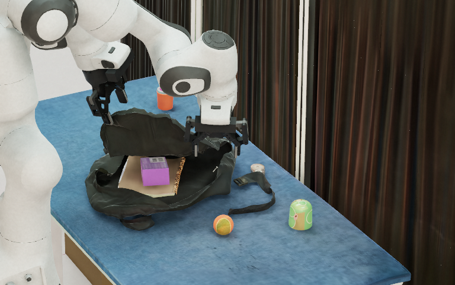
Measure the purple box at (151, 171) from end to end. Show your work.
True span ~ 6.6 cm
Edges: (141, 172), (168, 170)
Span in the image = sqrt((168 - 141)**2 + (172 - 170)**2) = 27 px
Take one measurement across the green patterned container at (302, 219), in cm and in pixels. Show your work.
True span ~ 5.4 cm
Edges: (289, 218), (312, 220)
Span in the image = sqrt((312 - 289)**2 + (220 - 218)**2) = 23 px
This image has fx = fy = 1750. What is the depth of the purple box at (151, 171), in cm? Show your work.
Depth = focal length * true span / span in the image = 1750 * 6.6 / 27 = 427.8 cm
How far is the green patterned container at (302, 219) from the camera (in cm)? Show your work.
Depth = focal length * true span / span in the image = 1750 * 5.4 / 23 = 410.9 cm
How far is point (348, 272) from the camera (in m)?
3.938
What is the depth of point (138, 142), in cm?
414.7
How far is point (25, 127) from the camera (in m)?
3.669
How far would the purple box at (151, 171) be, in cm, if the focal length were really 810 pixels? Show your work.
Depth = focal length * true span / span in the image = 810 * 6.6 / 27 = 198.0 cm
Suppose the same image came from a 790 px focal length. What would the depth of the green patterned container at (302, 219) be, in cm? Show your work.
Depth = focal length * true span / span in the image = 790 * 5.4 / 23 = 185.5 cm
